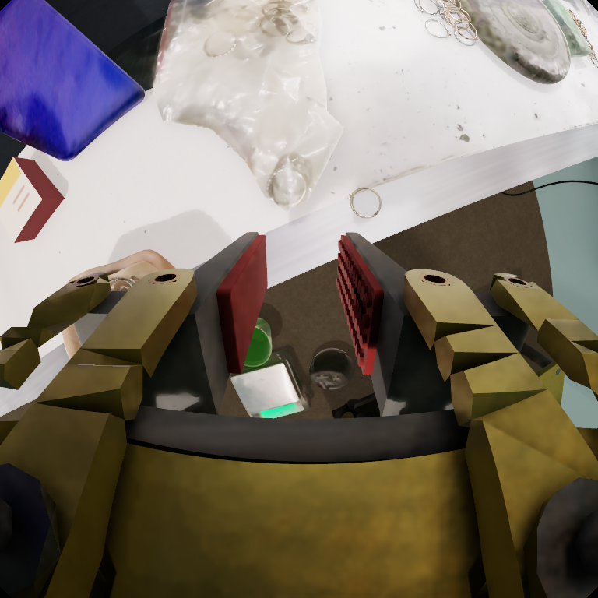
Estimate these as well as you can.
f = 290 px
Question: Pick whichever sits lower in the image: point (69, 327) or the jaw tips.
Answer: Point (69, 327) is lower in the image.

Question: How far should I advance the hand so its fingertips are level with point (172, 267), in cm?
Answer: Point (172, 267) is 1.6 centimetres ahead.

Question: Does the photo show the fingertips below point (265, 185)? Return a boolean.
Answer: True.

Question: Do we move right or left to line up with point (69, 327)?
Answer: Hmm, left.

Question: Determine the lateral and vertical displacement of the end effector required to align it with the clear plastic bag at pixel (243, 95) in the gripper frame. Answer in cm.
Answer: It's 3.4 centimetres left and 8.4 centimetres up in the gripper's frame.

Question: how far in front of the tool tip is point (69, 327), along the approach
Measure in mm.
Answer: Around 10 millimetres to go.

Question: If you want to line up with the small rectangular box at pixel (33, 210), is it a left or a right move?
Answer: Left, judging by the image.

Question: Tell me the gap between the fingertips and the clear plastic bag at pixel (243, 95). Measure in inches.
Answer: Close to 4.4 inches.

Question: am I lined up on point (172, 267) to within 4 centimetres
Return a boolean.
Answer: False

